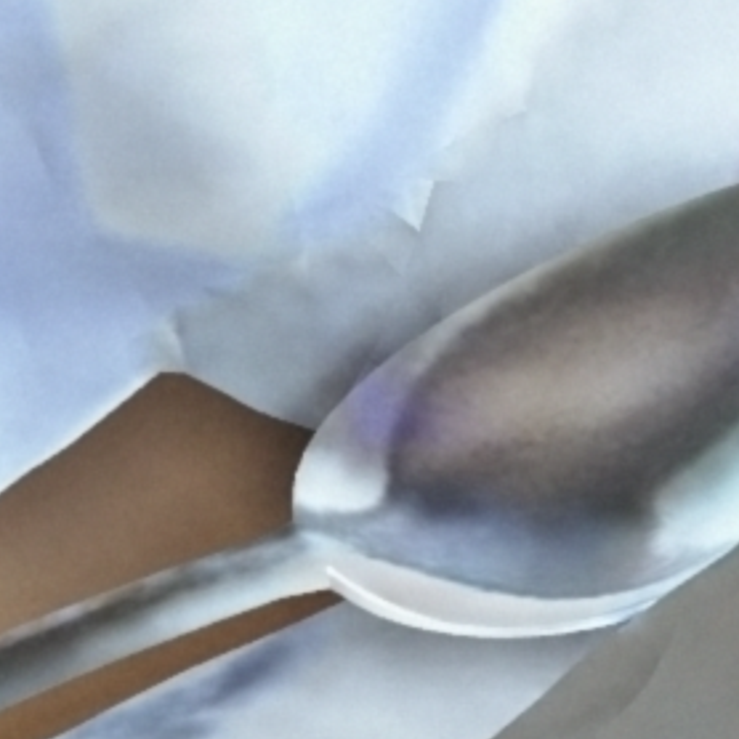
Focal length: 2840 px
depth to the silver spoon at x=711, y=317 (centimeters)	24.9
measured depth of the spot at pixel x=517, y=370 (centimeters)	25.0
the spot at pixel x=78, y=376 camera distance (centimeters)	24.1
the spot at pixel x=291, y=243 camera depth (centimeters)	25.5
